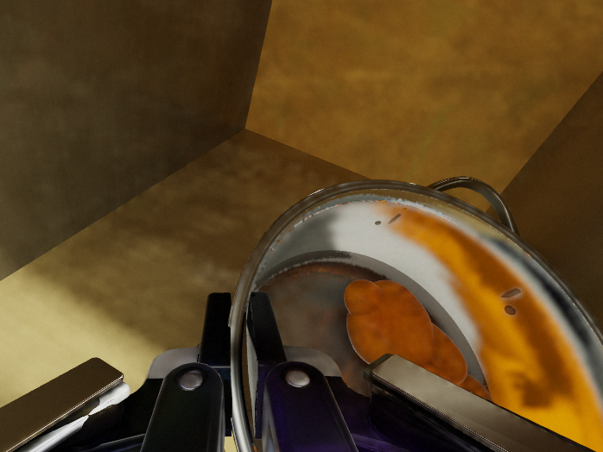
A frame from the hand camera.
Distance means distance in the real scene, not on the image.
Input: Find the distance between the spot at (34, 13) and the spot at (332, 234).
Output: 6.0 in
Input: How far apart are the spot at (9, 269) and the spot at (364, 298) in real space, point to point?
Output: 7.2 in
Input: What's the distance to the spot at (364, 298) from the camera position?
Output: 5.8 in
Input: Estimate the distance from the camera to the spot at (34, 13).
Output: 4.9 in
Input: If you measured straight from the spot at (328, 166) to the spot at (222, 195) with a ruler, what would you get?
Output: 5.5 in
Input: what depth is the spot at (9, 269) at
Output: 6.1 in
